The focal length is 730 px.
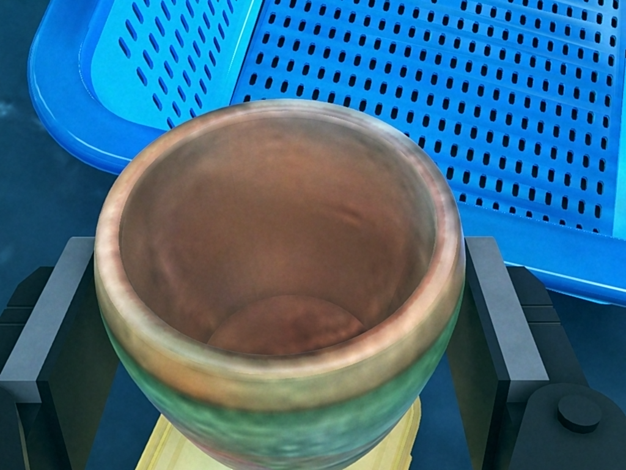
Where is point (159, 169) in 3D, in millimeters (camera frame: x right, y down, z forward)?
(-26, -11, 124)

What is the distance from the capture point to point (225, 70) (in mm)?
336

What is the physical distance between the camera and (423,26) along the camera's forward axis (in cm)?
35.9

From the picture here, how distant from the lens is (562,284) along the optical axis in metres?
0.21

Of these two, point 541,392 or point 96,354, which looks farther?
point 96,354

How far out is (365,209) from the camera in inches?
5.56

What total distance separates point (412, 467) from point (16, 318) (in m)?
0.21

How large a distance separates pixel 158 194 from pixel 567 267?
127mm

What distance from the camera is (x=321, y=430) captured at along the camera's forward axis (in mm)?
104

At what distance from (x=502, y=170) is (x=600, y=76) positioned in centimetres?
7.6

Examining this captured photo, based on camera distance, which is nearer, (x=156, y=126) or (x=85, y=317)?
(x=85, y=317)

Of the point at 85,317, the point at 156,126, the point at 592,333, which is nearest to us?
the point at 85,317

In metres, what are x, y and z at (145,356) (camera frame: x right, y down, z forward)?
(-0.023, 0.017, 0.101)

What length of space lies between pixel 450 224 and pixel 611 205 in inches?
9.77

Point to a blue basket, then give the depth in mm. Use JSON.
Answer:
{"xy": [555, 251], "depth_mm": 208}

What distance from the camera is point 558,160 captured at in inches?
13.24

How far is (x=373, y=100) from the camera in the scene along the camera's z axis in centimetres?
33.9

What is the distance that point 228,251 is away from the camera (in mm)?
150
